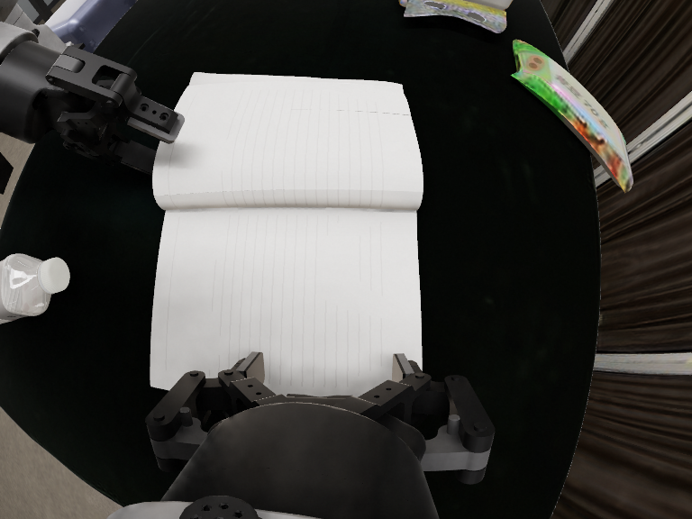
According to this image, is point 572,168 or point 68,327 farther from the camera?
point 572,168

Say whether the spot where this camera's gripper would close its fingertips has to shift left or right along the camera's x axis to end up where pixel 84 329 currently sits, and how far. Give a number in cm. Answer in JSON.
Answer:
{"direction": "left", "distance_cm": 23.4}

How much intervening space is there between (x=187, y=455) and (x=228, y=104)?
261mm

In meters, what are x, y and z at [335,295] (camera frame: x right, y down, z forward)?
(-0.007, 0.026, 0.226)

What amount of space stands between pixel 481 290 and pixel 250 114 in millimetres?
234

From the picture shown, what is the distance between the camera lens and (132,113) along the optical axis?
0.155m

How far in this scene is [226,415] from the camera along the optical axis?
0.145 m

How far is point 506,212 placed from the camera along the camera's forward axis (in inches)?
9.62

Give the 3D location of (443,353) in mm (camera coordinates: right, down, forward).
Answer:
(73, 70, 218)

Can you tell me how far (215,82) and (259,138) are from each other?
0.111m

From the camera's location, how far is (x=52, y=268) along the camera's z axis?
0.626ft

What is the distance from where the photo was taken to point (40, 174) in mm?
259

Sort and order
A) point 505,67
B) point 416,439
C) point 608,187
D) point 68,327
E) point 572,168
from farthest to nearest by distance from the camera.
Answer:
point 608,187 > point 505,67 > point 572,168 > point 68,327 > point 416,439

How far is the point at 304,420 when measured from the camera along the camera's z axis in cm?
6.9

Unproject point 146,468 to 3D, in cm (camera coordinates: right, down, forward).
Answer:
(-17.3, 18.1, 19.2)

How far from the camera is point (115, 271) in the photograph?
0.231 metres

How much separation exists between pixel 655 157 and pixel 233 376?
924 millimetres

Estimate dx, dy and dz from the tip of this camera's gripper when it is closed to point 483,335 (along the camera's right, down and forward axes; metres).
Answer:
(0.118, -0.012, 0.018)

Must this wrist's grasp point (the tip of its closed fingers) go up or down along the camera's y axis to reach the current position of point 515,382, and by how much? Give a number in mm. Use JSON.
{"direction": "down", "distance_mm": 27}

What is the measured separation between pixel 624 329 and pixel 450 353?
27.90 inches

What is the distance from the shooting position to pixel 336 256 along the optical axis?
232 mm

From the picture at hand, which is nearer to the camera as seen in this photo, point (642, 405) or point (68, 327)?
point (68, 327)

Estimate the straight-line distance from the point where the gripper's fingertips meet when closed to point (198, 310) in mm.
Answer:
108

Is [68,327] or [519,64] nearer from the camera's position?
[68,327]

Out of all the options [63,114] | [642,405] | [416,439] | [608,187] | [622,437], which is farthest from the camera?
[608,187]

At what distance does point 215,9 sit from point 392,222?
39.7 cm

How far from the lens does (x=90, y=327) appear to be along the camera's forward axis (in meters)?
0.219
